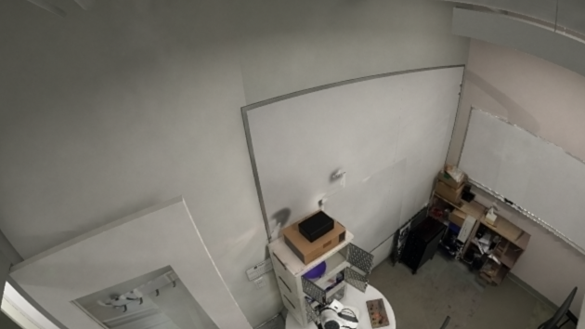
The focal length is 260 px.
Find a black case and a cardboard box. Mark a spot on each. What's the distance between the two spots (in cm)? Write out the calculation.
Black case: pixel (317, 230), depth ≈ 142.2 cm
Cardboard box: pixel (336, 235), depth ≈ 148.0 cm
Gap in the image plane ≈ 12.3 cm
Depth gap = 148.0 - 142.2 = 5.8 cm
Straight-line distance = √(gap in the image plane² + depth gap²) = √(12.3² + 5.8²) = 13.6 cm
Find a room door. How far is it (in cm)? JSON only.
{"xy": [166, 322], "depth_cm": 107.9}
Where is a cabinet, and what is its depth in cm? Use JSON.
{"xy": [279, 251], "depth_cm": 152.7}
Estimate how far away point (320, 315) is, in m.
1.155
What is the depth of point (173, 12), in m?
0.684
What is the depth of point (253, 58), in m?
0.985
